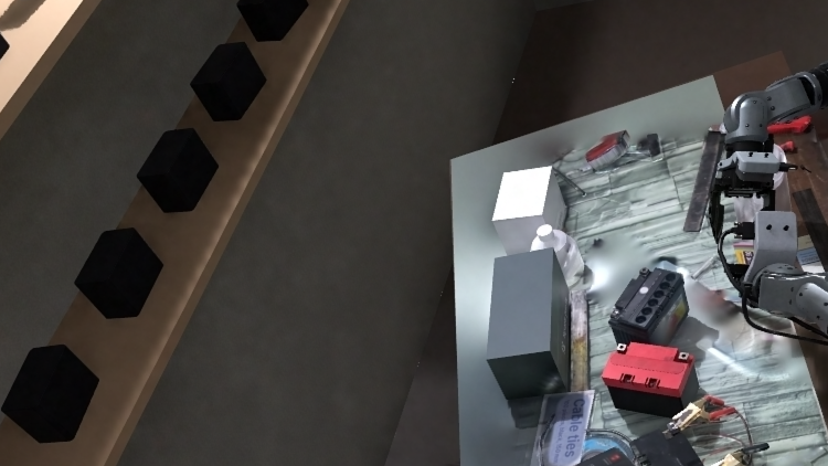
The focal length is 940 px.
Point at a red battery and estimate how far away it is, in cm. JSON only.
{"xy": [636, 385], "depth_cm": 135.6}
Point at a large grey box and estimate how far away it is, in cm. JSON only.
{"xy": [519, 305], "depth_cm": 149.8}
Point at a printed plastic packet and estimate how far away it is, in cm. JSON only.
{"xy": [566, 429], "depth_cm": 144.6}
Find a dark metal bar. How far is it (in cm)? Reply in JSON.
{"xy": [707, 178], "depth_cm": 164.1}
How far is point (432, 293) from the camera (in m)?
2.75
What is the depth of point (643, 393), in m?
1.37
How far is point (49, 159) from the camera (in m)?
1.51
